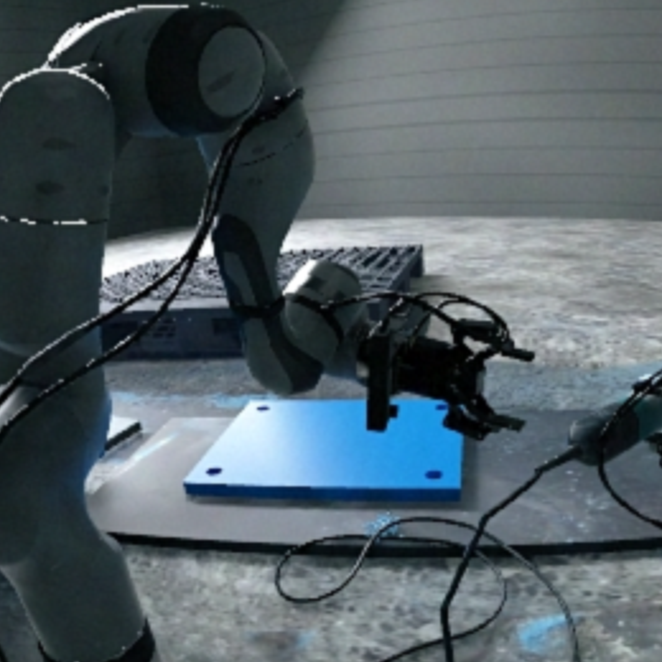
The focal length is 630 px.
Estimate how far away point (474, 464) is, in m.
1.070
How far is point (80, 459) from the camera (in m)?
0.444
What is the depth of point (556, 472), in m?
1.025
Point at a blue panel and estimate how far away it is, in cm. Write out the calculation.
Pixel: (342, 451)
Edge pixels: (208, 450), (462, 450)
Apparent span = 462 - 208 = 254 px
True span ~ 46.3 cm
Distance = focal length * true span / apparent span = 630 * 46.3 / 254 = 114.8 cm
